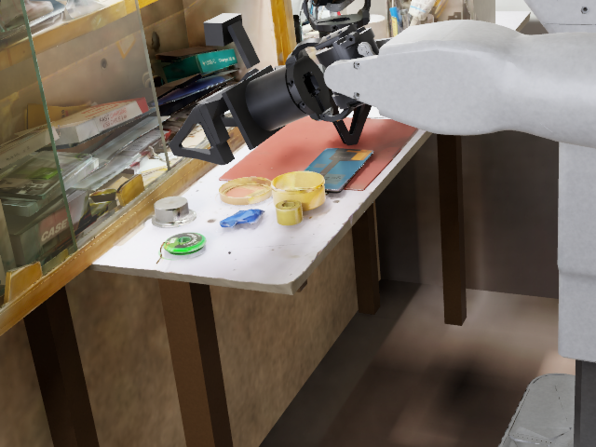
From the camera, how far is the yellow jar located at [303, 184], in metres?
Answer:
1.20
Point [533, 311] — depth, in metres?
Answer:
2.27
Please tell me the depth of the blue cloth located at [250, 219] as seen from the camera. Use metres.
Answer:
1.13
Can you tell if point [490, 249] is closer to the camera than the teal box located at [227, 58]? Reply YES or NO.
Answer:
NO.
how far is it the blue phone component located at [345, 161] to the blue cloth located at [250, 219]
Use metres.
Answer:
0.19
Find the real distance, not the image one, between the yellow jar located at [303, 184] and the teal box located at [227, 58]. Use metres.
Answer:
0.42
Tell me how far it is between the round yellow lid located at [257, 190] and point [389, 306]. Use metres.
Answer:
1.19
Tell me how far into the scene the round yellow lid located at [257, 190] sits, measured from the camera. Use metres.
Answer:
1.23
